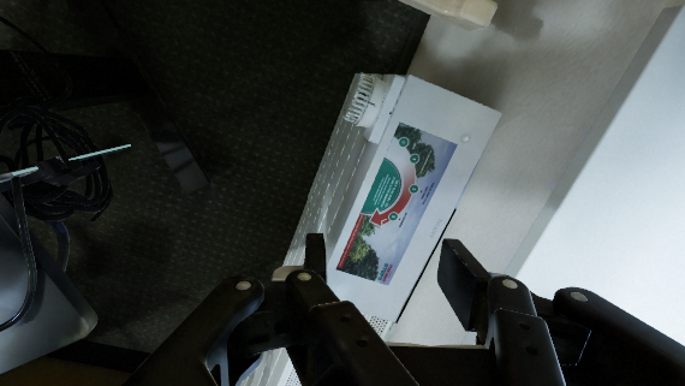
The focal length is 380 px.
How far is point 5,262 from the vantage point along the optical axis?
0.311 m

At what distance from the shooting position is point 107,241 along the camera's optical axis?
3.505 ft

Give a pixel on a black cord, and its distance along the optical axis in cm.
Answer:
[17, 184], 30.6 cm

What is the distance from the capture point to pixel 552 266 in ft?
1.057

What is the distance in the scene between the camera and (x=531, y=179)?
368 millimetres

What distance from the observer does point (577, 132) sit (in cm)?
33.4

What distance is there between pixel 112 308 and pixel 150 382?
130.4 centimetres

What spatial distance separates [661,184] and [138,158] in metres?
1.065

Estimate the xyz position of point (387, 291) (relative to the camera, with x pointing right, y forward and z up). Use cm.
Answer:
(5.9, 50.8, -13.2)

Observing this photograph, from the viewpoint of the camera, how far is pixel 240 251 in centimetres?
111.7

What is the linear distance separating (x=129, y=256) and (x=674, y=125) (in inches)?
47.55

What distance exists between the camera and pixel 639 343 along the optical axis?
0.098 m

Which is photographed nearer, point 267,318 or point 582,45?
point 267,318

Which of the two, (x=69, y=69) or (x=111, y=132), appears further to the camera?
(x=111, y=132)

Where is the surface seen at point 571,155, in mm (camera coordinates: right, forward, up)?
(190, 331, 30)

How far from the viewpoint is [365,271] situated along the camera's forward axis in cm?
49.4

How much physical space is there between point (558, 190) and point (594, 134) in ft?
0.158

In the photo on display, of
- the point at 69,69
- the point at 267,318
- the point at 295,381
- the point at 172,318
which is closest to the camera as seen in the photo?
the point at 267,318
